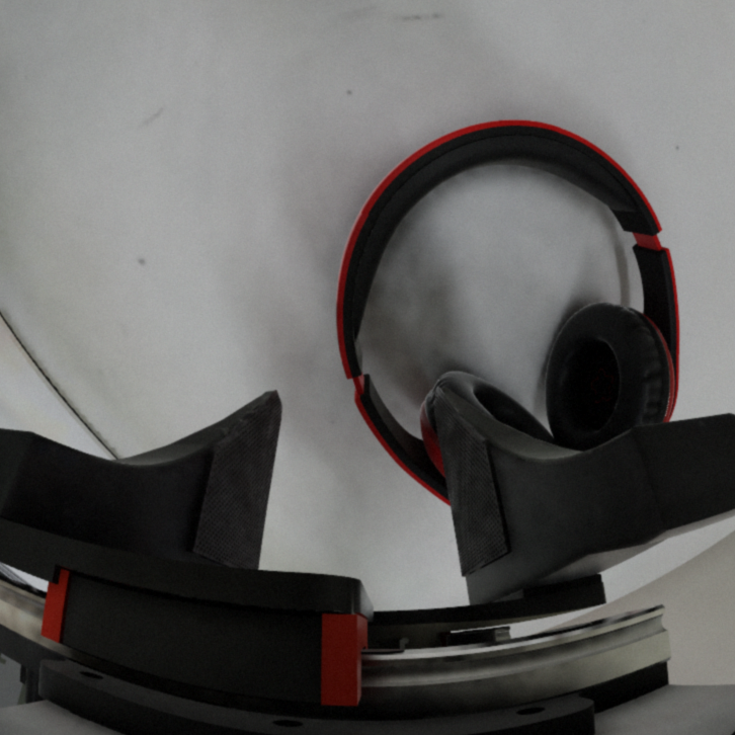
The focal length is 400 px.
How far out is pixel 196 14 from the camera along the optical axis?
0.390 feet

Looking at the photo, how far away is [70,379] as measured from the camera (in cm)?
21.7

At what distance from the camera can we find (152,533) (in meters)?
0.06

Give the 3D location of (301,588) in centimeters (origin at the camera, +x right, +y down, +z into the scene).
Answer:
(-0.5, 1.7, 2.7)

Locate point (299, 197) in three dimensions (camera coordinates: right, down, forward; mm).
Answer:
(-32, -80, 174)

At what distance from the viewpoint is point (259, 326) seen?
0.683ft

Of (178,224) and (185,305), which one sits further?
(185,305)

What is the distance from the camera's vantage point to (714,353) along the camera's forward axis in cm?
24.0

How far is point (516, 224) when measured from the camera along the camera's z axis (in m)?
0.18

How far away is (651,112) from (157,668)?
0.27 m

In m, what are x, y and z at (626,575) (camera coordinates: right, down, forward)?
(0.390, 0.315, 0.452)

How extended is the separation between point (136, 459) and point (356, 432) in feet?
0.61

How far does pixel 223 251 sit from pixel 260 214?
0.090 ft

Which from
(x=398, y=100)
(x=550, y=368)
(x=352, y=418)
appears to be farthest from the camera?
(x=352, y=418)

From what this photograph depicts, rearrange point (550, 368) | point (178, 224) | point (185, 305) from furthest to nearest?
point (550, 368), point (185, 305), point (178, 224)

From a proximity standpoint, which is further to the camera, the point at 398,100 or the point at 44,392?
the point at 44,392

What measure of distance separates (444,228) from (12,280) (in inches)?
10.39

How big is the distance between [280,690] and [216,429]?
0.282ft

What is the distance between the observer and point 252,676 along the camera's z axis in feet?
0.08

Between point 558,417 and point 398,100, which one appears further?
point 558,417

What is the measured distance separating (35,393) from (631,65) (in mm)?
422

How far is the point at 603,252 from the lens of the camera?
194mm

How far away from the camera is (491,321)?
0.705ft
